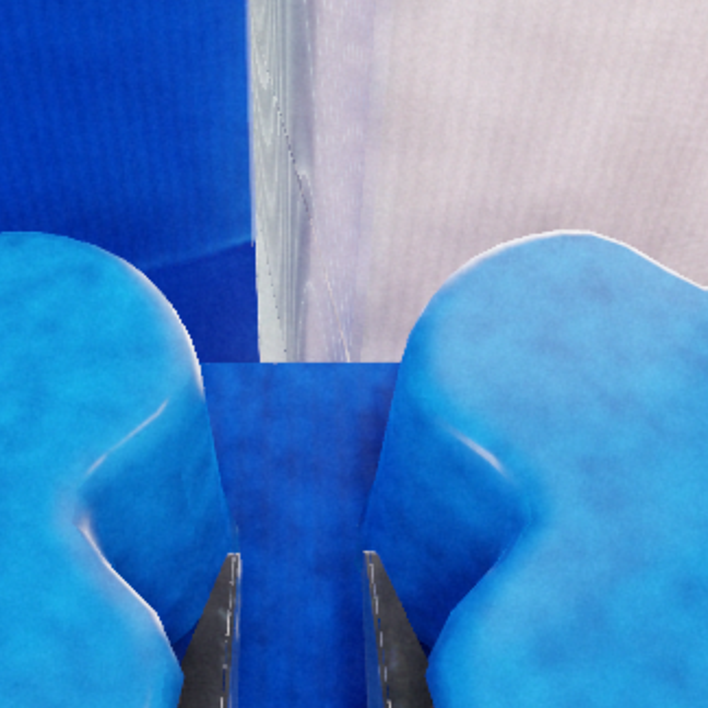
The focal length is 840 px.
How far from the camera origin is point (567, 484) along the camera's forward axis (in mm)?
109

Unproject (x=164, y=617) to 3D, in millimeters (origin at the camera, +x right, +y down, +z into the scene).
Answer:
(-33, 47, 141)

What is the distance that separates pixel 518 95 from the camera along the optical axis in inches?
8.58

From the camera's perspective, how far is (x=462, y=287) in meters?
0.134

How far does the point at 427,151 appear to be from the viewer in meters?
0.227

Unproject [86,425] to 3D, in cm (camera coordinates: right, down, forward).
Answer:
(-3.7, 0.9, 11.1)

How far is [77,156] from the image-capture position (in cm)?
26.4

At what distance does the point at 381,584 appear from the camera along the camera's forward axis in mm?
113

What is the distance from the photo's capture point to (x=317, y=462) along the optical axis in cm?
17.6

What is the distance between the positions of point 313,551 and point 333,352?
0.158m

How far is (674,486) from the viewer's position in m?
0.110

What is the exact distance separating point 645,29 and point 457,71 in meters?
0.054

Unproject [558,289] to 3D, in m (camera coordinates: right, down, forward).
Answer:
(0.034, -0.011, 0.136)

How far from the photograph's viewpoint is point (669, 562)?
10.1cm
